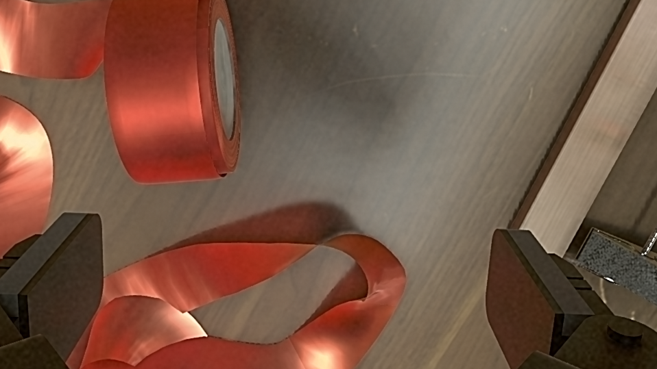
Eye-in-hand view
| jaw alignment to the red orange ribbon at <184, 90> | 1.8 inches to the left; 0.6 inches up. |
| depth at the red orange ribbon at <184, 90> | 9.7 inches. |
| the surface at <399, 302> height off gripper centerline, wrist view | 4.8 inches down. |
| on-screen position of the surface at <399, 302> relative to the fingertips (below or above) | Below. |
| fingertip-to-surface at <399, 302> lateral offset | 2.0 inches to the right. |
